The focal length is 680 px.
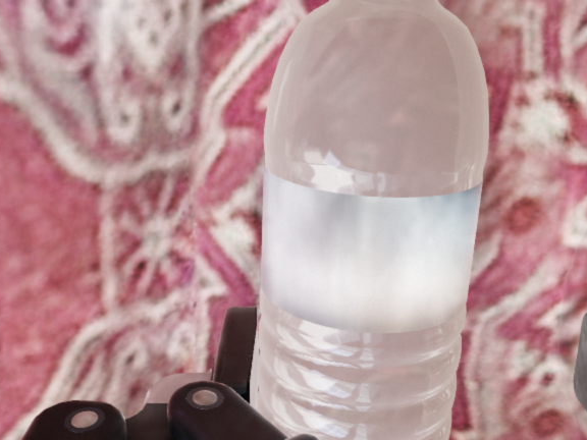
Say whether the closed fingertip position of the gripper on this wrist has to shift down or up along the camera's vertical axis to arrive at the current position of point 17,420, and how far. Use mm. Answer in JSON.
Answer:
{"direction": "down", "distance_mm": 24}

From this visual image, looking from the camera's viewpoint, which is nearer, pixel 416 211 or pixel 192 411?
pixel 192 411

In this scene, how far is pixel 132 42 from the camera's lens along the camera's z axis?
0.552 feet

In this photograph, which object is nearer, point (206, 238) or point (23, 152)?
point (23, 152)

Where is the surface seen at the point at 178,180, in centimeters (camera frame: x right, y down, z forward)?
(-3.3, -1.1, 19.4)

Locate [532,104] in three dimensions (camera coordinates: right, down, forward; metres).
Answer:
(0.072, -0.035, 0.206)

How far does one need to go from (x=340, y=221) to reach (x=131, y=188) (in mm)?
57

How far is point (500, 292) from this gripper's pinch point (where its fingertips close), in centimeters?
6.3

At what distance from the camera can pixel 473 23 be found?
0.195 metres

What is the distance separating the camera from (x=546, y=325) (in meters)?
0.226

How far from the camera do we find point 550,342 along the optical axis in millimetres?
229

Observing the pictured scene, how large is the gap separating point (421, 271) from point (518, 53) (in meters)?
0.075

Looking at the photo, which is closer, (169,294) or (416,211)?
(416,211)

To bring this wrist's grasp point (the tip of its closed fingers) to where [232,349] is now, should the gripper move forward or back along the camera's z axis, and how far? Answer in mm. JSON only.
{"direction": "back", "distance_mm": 35}

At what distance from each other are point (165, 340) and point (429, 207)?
0.088 m

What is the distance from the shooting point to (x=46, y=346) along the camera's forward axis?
17.3 cm

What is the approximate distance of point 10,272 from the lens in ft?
0.525

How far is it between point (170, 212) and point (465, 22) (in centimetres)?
10.0

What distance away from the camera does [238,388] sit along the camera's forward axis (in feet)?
0.399

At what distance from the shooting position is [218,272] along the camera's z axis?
8.29 inches

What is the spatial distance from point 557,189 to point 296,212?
0.295 feet

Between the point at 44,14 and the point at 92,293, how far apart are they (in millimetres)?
72

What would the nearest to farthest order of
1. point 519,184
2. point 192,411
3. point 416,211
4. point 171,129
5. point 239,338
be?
point 192,411 → point 239,338 → point 416,211 → point 171,129 → point 519,184

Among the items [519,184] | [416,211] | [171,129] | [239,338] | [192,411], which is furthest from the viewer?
[519,184]

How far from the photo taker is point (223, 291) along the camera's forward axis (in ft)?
0.701

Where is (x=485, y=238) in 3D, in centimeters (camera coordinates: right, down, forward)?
(6.0, 0.6, 21.4)

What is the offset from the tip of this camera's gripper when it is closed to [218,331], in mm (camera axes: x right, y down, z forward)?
(-52, 8, 47)
